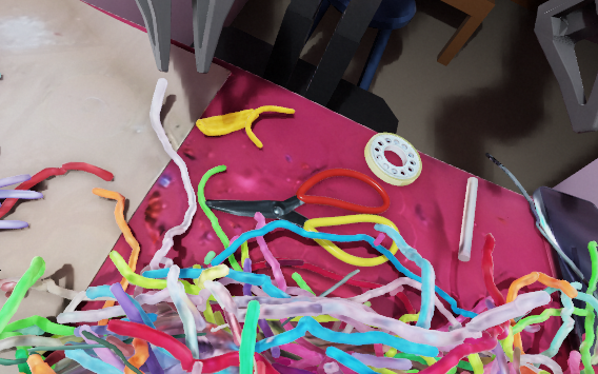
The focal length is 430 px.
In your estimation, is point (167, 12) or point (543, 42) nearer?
point (167, 12)

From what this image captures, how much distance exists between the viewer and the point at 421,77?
1.813 m

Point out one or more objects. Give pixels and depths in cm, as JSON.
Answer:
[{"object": "yellow petal", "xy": [224, 121], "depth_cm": 37.9}]

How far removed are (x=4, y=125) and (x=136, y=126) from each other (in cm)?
9.0

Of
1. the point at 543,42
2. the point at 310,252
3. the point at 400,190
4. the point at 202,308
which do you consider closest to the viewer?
the point at 202,308

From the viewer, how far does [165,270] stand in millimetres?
228

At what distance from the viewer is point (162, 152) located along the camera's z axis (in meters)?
0.344

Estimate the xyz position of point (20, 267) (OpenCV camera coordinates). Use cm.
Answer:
(-17.3, 4.9, 26.9)

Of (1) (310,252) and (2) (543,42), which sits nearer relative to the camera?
(2) (543,42)

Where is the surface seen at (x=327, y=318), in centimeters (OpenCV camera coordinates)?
(1.8, 8.2, 27.1)

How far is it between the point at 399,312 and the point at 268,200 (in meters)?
0.136

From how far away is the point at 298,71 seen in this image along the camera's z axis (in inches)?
47.19

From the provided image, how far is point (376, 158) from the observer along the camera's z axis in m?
0.412

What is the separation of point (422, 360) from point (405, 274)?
0.284ft

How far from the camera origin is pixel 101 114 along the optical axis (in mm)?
344

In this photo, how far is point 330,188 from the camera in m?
0.385

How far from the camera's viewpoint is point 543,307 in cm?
39.2

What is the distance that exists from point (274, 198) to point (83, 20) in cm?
24.3
